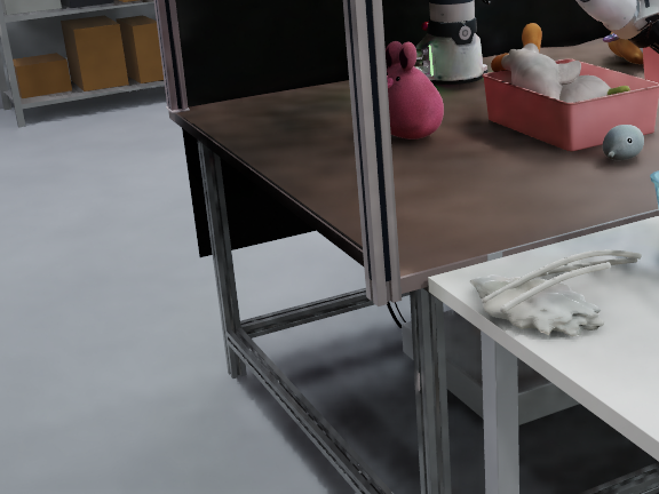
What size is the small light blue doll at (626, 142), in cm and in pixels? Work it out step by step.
True size ≈ 8.1 cm
Edges: (603, 142), (644, 142)
Size in pixels = 644 - 603 = 41 px
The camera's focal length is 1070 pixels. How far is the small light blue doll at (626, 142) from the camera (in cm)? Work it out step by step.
Distance from the camera = focal length × true size / size in pixels = 1070 × 8.1 / 41 = 211.4 cm
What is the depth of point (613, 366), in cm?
132.2
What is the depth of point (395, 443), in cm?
248.1
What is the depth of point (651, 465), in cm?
211.1
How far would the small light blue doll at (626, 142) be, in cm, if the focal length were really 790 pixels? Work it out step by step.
Distance from the camera = focal length × true size / size in pixels = 790 × 8.1 / 41 = 156.1 cm
